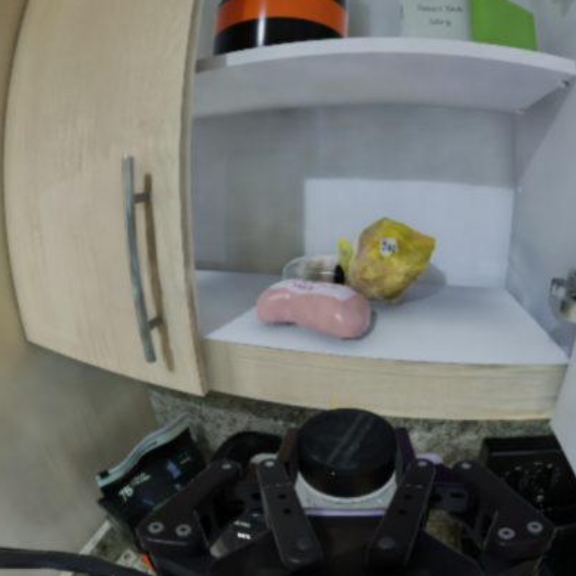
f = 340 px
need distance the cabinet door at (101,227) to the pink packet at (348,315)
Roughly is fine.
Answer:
12 in
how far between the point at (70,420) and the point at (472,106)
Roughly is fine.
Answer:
37 in
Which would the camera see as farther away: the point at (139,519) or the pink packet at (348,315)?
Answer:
the point at (139,519)
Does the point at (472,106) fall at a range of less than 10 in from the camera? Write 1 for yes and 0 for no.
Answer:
0
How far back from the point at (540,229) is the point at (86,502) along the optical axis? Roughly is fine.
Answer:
9 in
